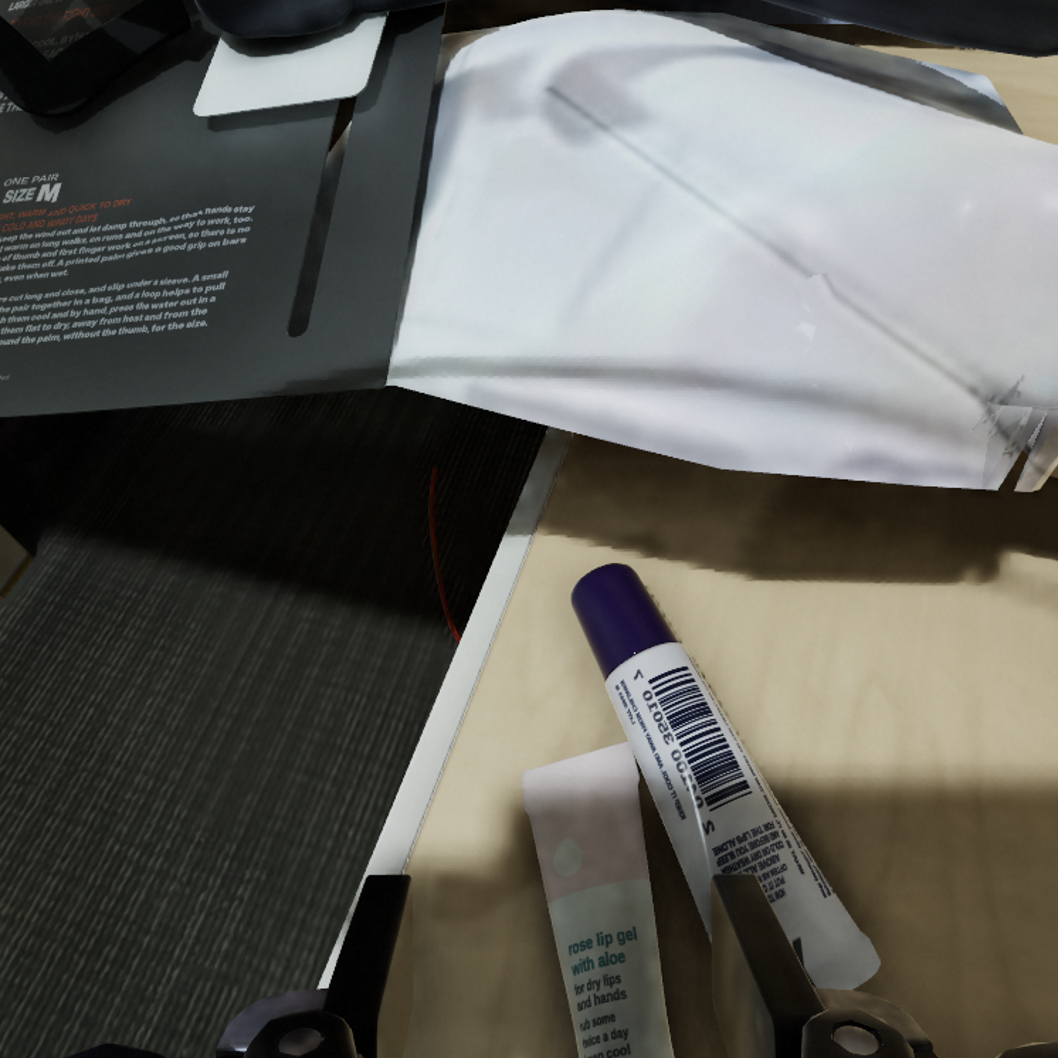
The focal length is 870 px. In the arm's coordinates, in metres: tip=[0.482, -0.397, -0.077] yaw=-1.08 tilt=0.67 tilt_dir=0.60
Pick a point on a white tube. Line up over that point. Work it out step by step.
White tube: pixel (596, 906)
Spot straight below the gripper: (564, 935)
Gap right in the image: about 0.005 m
Gap up in the image: about 0.004 m
Image right, in the arm's axes = (cos(yaw), sin(yaw)) = (cos(-1.08), sin(-1.08)) = (0.471, -0.882)
Image up, in the arm's axes = (-sin(yaw), cos(yaw)) = (0.882, 0.471)
Move = gap right * image right + gap up * image up = 0.005 * (0.471, -0.882) + 0.004 * (0.882, 0.471) = (0.006, -0.003) m
Target = tip + move = (0.482, -0.397) + (0.006, -0.003) = (0.488, -0.400) m
Distance to move = sqrt(0.006^2 + (-0.003)^2) = 0.007 m
Lined up already (within 0.02 m)? 0.007 < 0.02, so yes
